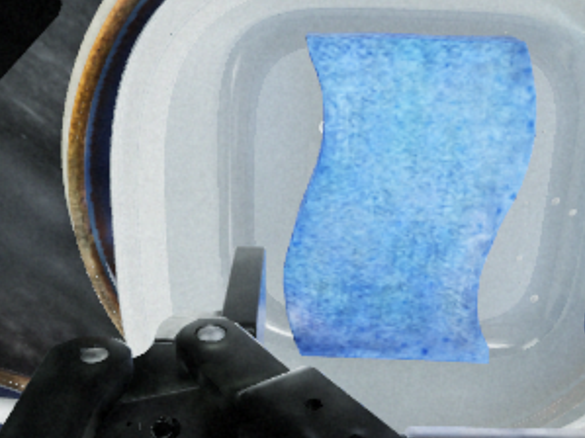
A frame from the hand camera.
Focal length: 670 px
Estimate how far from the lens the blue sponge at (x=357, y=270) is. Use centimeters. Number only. 23.3
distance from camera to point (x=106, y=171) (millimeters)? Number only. 248
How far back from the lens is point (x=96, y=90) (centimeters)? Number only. 23.3
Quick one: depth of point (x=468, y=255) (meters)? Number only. 0.228
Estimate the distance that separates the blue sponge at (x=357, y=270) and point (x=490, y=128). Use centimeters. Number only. 6.6
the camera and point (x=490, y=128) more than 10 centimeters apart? yes
